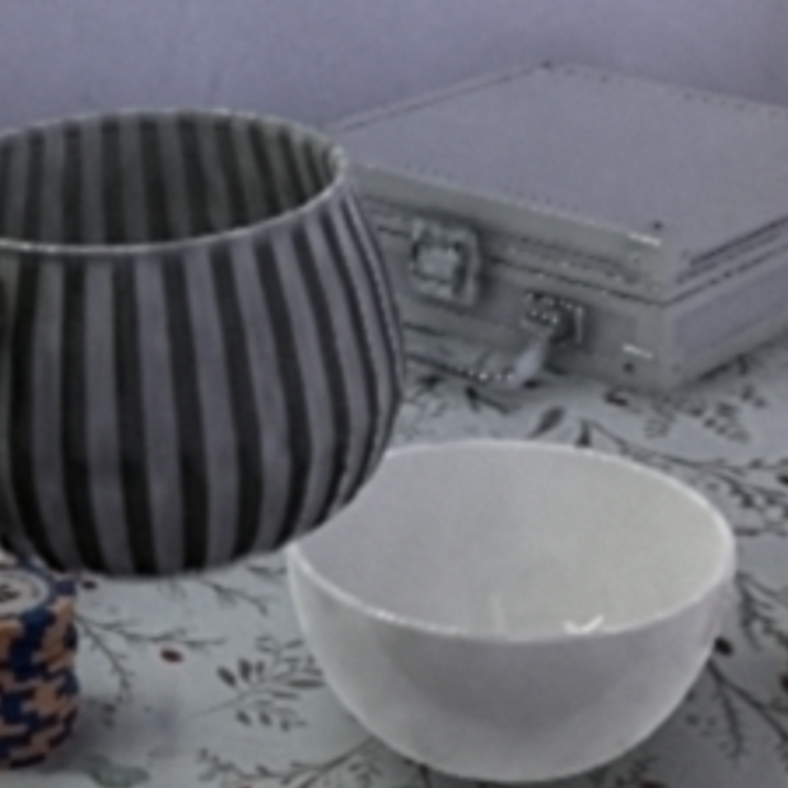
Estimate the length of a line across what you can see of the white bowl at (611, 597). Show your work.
True size: about 11.2 cm
Edge pixels: (294, 609), (724, 609)
Apparent size = 724 - 294 = 430 px
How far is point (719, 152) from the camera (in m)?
0.950
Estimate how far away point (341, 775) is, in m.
0.604
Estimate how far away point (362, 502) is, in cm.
65.3
